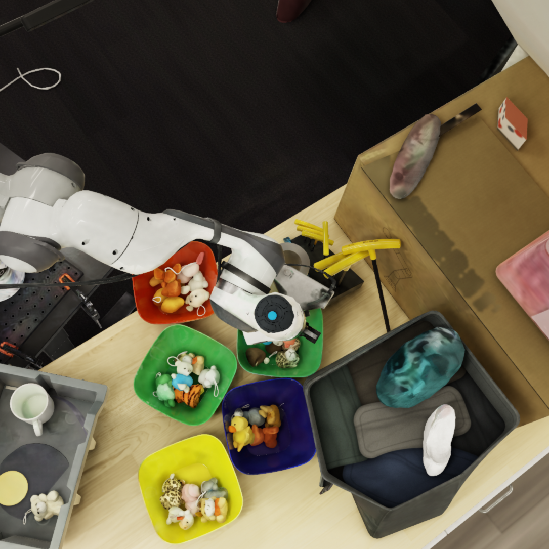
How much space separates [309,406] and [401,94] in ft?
6.614

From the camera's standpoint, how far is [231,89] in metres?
3.038

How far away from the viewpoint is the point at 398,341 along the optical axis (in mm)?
1525

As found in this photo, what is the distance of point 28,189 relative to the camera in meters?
1.262

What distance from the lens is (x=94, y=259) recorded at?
192.2 centimetres

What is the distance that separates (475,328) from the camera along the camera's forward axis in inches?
61.11

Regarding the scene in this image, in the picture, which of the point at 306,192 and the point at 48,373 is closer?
the point at 48,373

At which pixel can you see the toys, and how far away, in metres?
[196, 282], 1.775 metres

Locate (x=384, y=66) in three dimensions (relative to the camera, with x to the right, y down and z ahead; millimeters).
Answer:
(472, -889, 3147)

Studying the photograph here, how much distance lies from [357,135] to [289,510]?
1.778 metres

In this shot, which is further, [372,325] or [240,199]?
[240,199]

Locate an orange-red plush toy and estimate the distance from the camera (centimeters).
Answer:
[269,440], 167.1 centimeters

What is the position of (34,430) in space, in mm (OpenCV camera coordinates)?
(-531, 345, 1645)

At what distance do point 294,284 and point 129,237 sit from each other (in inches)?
15.50

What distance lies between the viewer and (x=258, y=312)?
1337 mm

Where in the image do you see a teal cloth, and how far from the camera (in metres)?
(440,353), 1.430 metres

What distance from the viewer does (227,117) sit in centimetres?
299.1

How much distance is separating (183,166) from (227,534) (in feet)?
5.360

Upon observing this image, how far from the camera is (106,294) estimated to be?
269.2cm

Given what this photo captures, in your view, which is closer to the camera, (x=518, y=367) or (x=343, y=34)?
(x=518, y=367)
